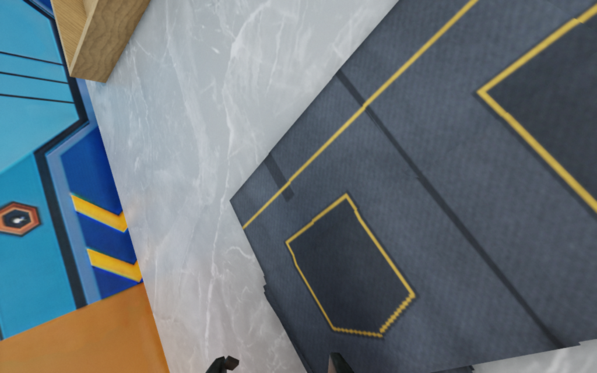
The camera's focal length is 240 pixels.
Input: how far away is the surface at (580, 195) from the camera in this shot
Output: Around 86mm.
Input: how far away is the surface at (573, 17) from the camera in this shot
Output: Around 84mm.
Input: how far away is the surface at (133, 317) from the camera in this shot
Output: Around 355mm.
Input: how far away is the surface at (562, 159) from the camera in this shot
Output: Around 88mm.
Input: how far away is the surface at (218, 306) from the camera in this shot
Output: Around 254mm.
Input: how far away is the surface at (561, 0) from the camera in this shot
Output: Around 86mm.
